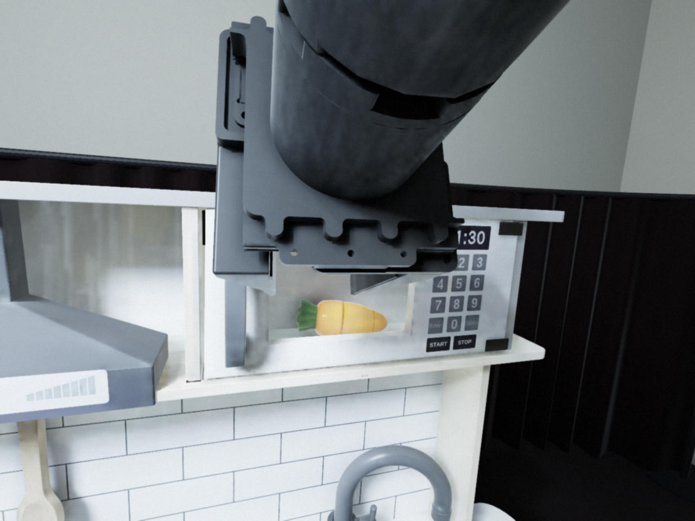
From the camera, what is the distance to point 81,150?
131.8cm

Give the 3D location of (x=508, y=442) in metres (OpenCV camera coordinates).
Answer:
(0.658, 0.744, 1.452)

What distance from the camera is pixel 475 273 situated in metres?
0.317

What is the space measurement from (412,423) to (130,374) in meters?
0.328

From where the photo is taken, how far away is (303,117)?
3.58 inches

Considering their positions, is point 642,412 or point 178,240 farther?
point 642,412

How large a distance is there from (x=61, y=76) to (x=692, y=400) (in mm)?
2564

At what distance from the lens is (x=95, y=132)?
1.323 meters

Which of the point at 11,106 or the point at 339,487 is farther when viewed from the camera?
the point at 11,106

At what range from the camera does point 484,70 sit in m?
0.067

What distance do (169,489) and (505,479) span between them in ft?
4.260

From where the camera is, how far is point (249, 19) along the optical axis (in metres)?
1.419

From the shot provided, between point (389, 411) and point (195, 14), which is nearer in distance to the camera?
point (389, 411)

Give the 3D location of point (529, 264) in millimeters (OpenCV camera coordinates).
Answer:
(687, 15, 1346)

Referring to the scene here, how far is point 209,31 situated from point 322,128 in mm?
1641

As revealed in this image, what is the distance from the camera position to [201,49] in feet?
4.542

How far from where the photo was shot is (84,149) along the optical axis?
1.321 metres

